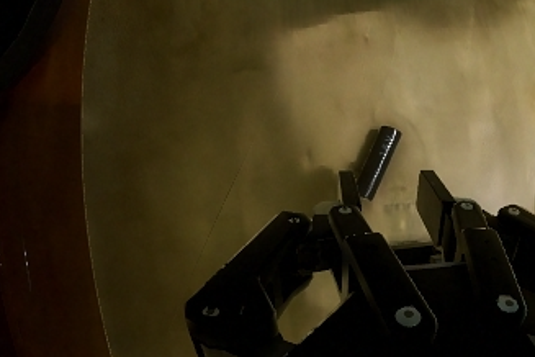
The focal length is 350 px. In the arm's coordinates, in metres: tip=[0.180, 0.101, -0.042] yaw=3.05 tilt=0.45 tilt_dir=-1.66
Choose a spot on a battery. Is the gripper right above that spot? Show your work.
Battery: at (382, 158)
Where the gripper would land: (370, 186)
Error right in the image ~ 0.007 m
Error up in the image ~ 0.017 m
Image right, in the arm's axes = (cos(yaw), sin(yaw)) = (cos(3.05), sin(3.05)) = (-0.996, 0.091)
Image up, in the arm's axes = (-sin(yaw), cos(yaw)) = (-0.091, -0.996)
Move = error right * image right + error up * image up = 0.007 * (-0.996, 0.091) + 0.017 * (-0.091, -0.996) = (-0.009, -0.016) m
New position = tip + move = (0.180, 0.101) + (-0.009, -0.016) = (0.171, 0.085) m
Length of the move = sqrt((-0.009)**2 + (-0.016)**2) = 0.018 m
Lined up (within 0.02 m)? 0.018 < 0.02, so yes
